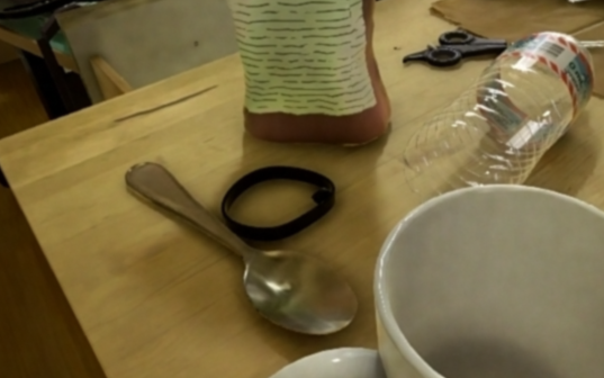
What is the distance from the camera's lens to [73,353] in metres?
1.36

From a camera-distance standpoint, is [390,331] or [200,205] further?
[200,205]

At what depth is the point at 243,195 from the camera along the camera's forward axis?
13.35 inches

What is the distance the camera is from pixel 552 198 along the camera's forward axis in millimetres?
171

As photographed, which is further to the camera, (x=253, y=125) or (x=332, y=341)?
(x=253, y=125)

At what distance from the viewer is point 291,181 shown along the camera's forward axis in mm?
344

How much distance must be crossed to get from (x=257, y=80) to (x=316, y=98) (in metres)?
0.04

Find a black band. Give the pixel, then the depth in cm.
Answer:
[326,194], 31.6 cm

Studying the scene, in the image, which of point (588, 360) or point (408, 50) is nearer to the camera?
point (588, 360)

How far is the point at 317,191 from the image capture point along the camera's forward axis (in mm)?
317

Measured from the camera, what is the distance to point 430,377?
5.13 inches

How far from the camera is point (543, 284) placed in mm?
193

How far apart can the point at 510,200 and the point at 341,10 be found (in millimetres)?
170

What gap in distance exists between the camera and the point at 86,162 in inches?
15.05

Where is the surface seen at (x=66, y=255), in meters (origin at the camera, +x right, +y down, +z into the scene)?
(-0.129, 0.036, 0.317)

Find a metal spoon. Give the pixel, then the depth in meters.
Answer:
(331, 306), 0.258 meters

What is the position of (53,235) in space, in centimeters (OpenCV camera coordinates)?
(-14.2, 2.6, 33.0)

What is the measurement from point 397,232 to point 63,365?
53.70 inches

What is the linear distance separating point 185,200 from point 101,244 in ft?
0.17

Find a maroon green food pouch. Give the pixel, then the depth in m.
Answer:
[308,74], 0.330 m
